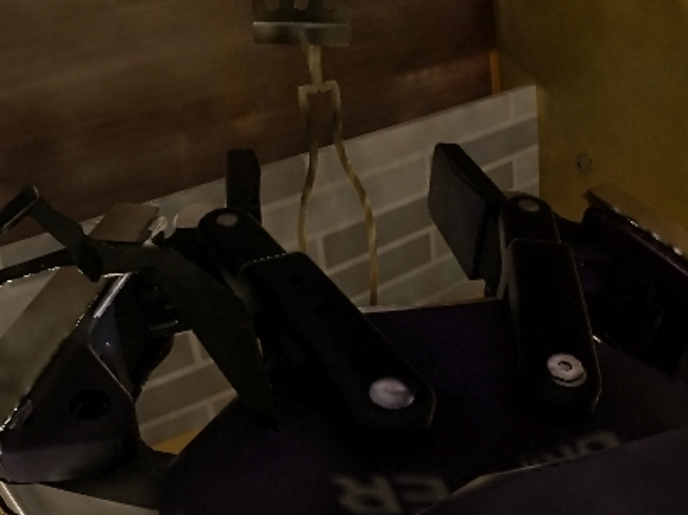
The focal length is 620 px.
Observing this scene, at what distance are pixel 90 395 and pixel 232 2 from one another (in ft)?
0.56

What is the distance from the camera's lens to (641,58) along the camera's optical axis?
9.05 inches

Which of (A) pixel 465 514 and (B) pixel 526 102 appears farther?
(B) pixel 526 102

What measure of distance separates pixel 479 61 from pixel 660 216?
18.7 centimetres

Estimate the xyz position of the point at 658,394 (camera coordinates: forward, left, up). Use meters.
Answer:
(0.088, -0.049, -0.022)

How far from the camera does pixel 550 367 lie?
0.08 metres

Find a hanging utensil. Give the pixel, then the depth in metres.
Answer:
(316, 31), 0.165 metres

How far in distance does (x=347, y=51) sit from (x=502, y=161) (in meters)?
0.09

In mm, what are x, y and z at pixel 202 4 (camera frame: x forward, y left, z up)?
(202, 49, 89)

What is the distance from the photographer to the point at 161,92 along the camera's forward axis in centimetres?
20.4

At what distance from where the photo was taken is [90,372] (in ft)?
0.27

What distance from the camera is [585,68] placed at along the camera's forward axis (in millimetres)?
255

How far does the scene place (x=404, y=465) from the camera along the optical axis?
0.08 meters

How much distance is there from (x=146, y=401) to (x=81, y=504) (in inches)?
5.60

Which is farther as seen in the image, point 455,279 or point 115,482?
point 455,279

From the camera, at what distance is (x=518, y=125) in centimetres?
28.1

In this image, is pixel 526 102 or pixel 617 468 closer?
pixel 617 468

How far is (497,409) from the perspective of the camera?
0.08 metres
